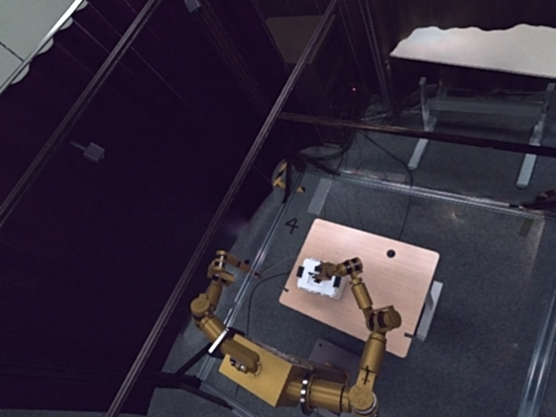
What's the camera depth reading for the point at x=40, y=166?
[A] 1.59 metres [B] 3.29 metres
A
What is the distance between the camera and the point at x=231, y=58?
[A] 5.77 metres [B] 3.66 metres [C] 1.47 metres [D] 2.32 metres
D
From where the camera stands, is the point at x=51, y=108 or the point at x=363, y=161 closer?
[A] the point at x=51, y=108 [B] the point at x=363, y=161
A
